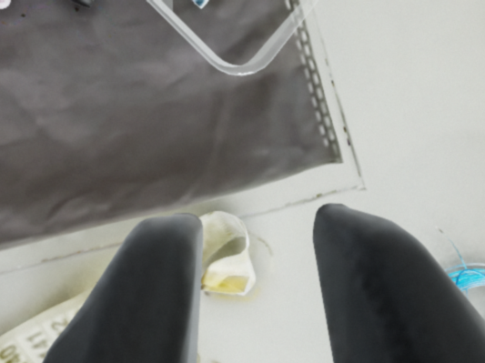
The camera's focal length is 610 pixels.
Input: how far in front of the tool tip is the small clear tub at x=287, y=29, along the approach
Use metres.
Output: 0.119 metres.
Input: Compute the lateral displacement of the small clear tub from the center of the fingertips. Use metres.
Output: Looks like 0.019 metres right.
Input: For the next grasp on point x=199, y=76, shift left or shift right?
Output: I'm going with left.
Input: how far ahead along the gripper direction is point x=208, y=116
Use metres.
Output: 0.115 metres ahead.
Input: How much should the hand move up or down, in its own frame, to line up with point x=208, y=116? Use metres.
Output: You'd move 0.034 metres down.
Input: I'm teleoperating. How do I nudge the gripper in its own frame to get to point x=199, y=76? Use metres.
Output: You'd move 0.012 metres left, 0.022 metres down and 0.124 metres forward.
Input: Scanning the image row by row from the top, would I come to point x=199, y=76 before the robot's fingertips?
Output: Yes.
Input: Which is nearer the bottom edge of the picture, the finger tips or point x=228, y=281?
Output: Point x=228, y=281 is closer to the bottom edge than the finger tips.
